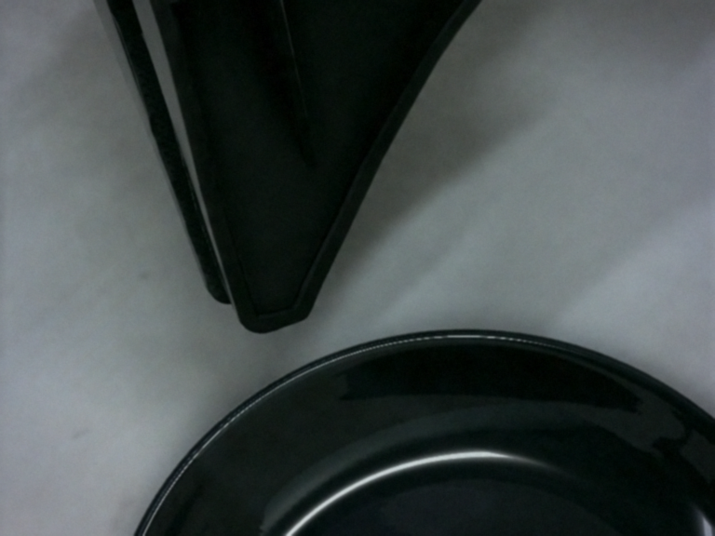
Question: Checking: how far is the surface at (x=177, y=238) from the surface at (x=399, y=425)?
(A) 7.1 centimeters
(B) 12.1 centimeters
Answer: A

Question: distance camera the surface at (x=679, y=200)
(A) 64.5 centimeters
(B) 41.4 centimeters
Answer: A

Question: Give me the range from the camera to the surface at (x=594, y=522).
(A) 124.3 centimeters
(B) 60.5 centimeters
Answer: B

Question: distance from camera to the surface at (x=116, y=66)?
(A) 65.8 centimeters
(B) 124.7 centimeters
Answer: A

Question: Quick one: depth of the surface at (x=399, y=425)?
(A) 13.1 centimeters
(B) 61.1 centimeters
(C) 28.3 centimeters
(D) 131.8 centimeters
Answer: B

